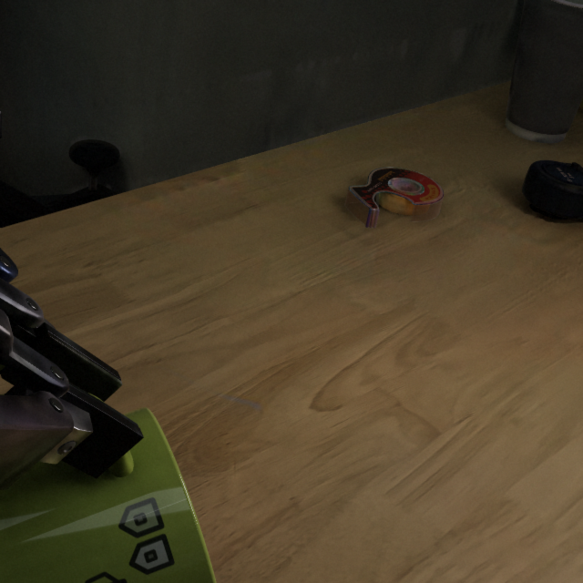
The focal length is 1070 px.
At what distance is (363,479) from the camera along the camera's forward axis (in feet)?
1.871

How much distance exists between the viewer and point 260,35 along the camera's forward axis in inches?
70.07

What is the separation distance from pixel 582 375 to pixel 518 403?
6.2cm

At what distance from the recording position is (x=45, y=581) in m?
0.341

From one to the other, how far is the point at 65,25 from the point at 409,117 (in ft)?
3.127

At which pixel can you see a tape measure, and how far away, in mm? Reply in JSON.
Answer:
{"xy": [547, 198], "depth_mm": 860}

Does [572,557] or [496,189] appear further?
[496,189]

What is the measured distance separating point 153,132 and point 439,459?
1217mm

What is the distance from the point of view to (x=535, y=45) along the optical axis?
972 mm

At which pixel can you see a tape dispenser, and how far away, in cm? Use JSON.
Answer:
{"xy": [418, 189], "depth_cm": 85.5}

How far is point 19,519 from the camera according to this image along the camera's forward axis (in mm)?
346

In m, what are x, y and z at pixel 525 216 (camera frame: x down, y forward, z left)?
(-0.061, 0.876, -0.191)

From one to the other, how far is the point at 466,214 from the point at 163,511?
558 mm

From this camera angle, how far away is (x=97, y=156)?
172.9cm

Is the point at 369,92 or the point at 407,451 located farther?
the point at 369,92

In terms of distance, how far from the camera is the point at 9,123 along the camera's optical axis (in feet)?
6.584

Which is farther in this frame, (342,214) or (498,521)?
(342,214)

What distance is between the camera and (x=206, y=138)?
1.804 metres

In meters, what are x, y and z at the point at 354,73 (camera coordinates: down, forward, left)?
(-0.409, 2.009, -0.119)
